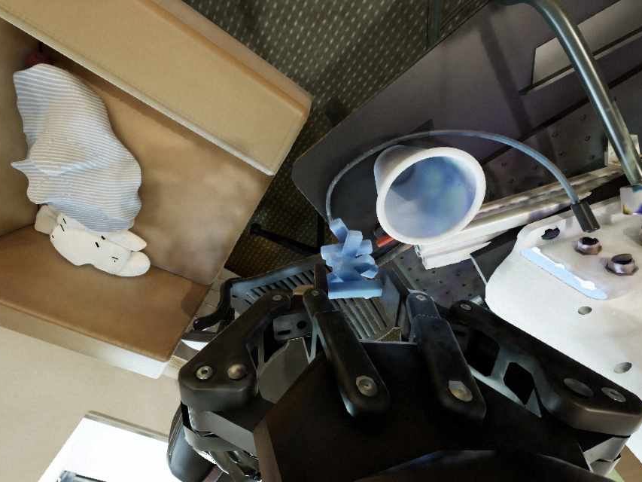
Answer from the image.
What's the front-to-back distance from the light blue bars located at (354, 286) to the white cup located at (450, 196), relative to the camera? Write numbers in words.
Answer:
eighty-six millimetres
camera to the blue cable located at (495, 136) distance pls
Write numbers in words.
Answer:
two hundred thirty-seven millimetres
Which is closer: the surface at (633, 245), the surface at (83, 69)?
Answer:
the surface at (633, 245)
